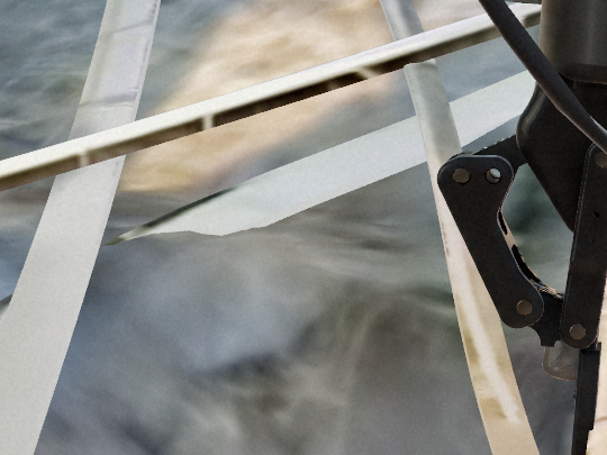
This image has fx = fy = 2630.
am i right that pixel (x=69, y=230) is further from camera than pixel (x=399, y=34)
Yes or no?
No.
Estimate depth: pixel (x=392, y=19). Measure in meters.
1.38 meters.
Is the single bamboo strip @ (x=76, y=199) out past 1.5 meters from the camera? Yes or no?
No.
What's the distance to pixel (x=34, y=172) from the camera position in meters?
1.23 meters.
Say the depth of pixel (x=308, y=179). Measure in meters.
1.25 meters.
